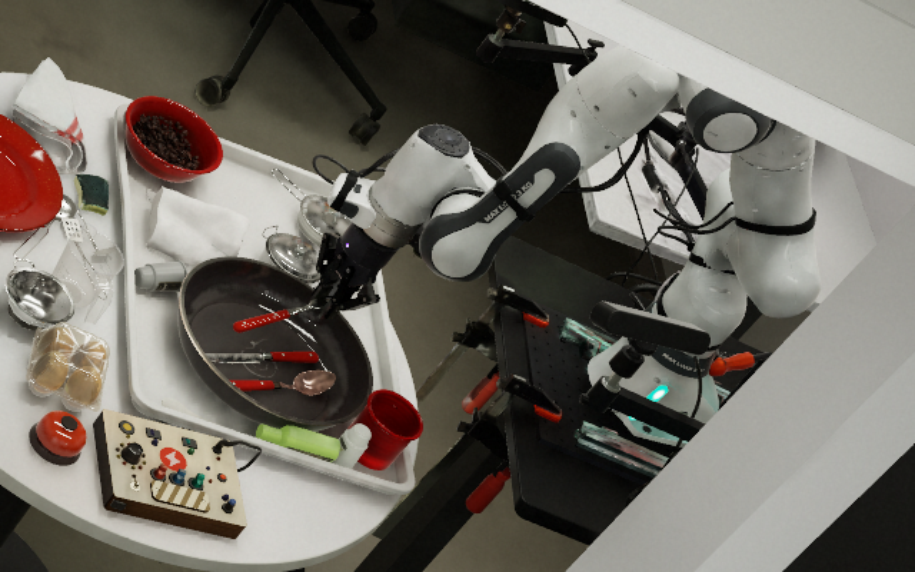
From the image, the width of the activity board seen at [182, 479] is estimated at 0.2m.
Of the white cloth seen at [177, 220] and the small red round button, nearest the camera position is the small red round button.
